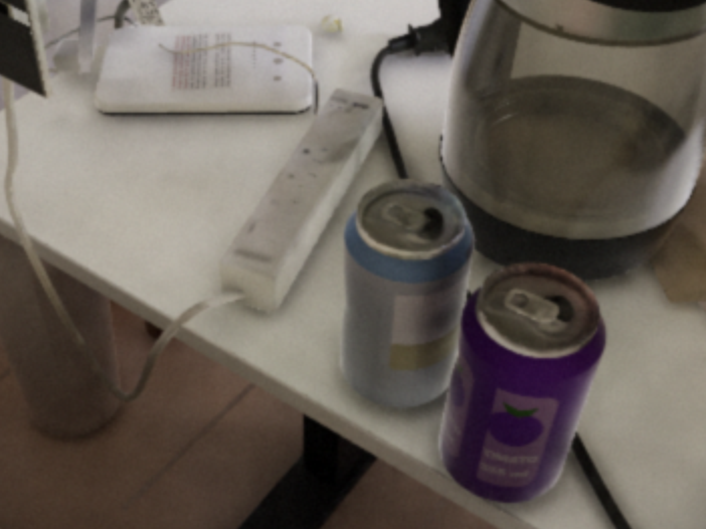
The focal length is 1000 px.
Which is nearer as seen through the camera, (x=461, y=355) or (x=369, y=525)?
(x=461, y=355)

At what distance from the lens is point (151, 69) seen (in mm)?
779

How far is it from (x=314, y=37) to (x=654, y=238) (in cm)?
34.8

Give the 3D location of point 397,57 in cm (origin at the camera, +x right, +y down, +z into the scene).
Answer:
(3.5, -16.8, 82.1)

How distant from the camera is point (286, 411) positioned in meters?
1.49

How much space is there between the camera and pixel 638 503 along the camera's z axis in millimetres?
530

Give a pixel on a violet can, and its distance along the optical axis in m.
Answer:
(521,340), 0.450 m

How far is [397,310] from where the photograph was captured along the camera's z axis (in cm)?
50.4

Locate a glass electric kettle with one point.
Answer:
[590,143]

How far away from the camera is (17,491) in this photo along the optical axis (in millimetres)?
1367

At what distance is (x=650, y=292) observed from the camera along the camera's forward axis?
640mm

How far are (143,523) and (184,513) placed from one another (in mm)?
57

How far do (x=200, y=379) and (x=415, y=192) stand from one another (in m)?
1.06

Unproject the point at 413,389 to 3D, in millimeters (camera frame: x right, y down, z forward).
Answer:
(32, 68, 549)

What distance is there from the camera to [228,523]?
4.424ft

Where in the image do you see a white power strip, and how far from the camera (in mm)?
[274, 236], 618 mm

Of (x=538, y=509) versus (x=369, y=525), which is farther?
(x=369, y=525)

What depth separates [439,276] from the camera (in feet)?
1.61

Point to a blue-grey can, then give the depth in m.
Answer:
[399, 353], 0.526 m

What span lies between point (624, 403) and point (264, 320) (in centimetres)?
21.4

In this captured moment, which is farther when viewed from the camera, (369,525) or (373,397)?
(369,525)
